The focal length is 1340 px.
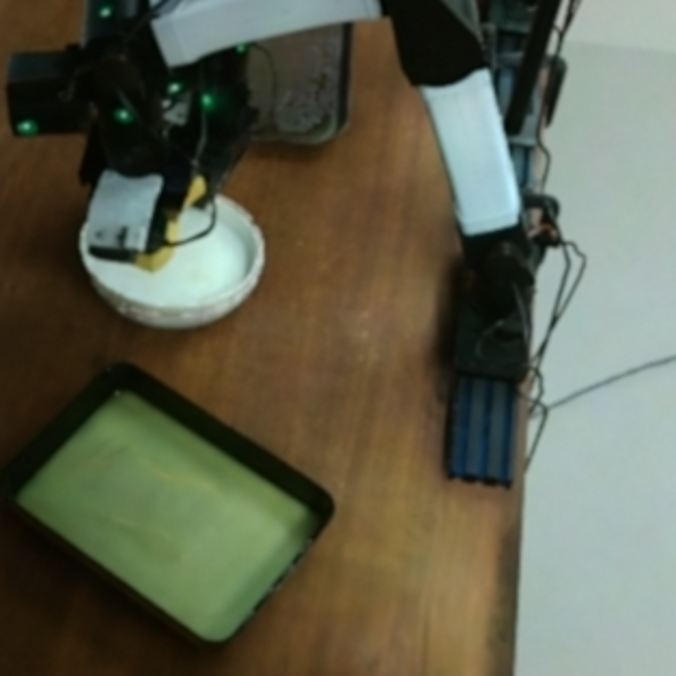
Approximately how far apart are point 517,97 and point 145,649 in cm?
71.4

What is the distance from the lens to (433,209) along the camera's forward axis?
148.6 centimetres

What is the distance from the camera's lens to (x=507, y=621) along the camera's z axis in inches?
47.45

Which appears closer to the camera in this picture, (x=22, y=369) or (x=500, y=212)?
(x=500, y=212)

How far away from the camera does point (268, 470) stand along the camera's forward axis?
1.248 m

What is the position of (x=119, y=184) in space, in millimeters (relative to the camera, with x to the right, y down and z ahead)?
(-192, -135, 1173)

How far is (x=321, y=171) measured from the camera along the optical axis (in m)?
1.508

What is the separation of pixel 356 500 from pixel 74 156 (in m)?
0.528

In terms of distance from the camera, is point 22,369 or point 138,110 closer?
point 138,110

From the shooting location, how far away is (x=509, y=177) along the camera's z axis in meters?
1.212

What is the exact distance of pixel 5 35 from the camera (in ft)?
5.259

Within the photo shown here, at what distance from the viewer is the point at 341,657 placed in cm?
117.0

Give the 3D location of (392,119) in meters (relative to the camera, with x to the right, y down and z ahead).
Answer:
(0.061, -0.250, 1.563)

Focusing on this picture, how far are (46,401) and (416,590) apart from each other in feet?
1.320

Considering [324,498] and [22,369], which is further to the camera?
[22,369]

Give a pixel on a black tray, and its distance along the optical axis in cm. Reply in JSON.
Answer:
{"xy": [134, 457], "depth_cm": 126.1}

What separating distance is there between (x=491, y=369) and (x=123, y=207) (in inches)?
15.54

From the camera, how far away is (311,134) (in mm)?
1536
